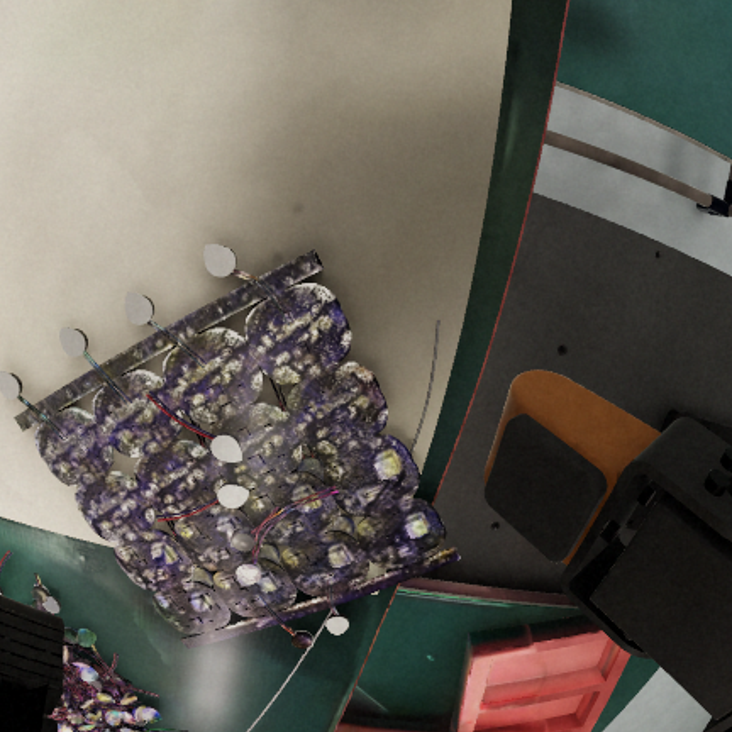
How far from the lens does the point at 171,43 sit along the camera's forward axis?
0.108 metres

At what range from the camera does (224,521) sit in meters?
0.147

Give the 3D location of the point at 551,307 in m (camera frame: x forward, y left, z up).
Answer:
(0.528, -0.200, 0.064)

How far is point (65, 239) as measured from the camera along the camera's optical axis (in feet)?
0.398

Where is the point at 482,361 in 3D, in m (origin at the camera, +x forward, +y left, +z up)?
(0.142, -0.033, 0.001)

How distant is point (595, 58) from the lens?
430 millimetres

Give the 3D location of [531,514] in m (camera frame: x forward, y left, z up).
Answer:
(0.087, -0.030, -0.026)

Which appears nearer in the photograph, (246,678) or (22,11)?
(22,11)

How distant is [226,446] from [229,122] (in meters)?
0.086

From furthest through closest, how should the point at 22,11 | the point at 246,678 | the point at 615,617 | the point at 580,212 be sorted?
the point at 580,212 → the point at 246,678 → the point at 22,11 → the point at 615,617

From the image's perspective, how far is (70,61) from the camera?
106mm

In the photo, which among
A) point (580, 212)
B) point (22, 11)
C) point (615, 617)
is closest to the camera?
point (615, 617)

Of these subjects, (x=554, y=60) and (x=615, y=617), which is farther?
(x=554, y=60)

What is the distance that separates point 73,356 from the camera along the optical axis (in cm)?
12.8

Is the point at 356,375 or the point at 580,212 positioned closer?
the point at 356,375

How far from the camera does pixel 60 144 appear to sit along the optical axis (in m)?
0.113

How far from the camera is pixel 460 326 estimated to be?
0.137 m

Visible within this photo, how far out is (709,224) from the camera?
915 mm

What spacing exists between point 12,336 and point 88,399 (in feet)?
0.103

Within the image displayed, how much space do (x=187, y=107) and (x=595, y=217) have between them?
0.495m

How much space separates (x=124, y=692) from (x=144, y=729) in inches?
1.24

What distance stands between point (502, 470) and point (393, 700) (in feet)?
2.398

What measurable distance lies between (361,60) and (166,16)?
5.3 centimetres
